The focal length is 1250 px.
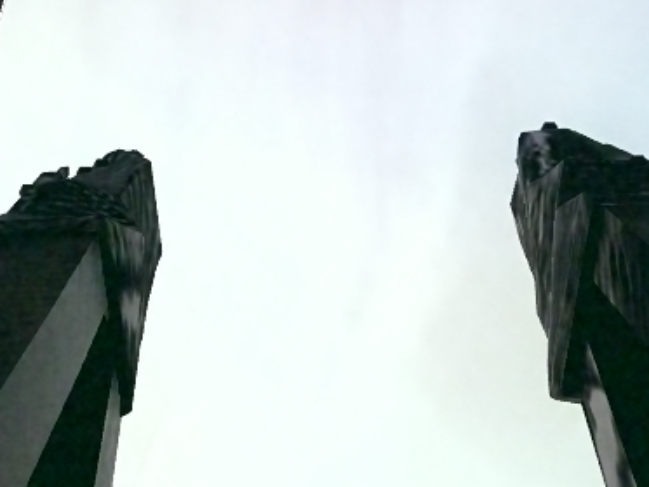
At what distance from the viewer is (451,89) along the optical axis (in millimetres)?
270

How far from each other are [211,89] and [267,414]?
0.289 feet

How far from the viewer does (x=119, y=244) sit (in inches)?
4.65

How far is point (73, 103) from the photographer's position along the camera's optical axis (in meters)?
0.382

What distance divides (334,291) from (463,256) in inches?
1.71

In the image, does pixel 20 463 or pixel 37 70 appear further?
pixel 37 70

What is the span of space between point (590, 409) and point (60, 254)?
0.057 metres

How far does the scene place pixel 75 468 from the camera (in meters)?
0.118

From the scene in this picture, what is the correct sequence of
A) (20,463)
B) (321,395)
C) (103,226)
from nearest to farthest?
(20,463), (103,226), (321,395)

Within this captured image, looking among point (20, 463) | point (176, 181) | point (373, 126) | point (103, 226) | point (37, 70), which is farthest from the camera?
point (37, 70)

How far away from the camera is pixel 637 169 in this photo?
0.418 ft

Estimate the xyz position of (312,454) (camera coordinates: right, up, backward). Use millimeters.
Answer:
(-3, -54, -322)

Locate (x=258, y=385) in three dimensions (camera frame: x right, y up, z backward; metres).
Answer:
(-0.018, -0.038, -0.334)

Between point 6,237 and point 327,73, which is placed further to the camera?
point 327,73

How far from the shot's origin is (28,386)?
90 millimetres

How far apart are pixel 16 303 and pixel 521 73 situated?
175mm

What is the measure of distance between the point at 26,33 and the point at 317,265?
147 millimetres

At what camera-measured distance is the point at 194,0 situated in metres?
0.332

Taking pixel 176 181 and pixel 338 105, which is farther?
pixel 176 181

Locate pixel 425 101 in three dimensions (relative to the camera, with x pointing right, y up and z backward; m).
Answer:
(0.022, 0.031, -0.276)

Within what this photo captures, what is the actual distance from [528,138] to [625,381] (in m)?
0.031

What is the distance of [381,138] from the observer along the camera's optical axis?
0.944 feet

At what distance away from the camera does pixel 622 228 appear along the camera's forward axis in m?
0.114
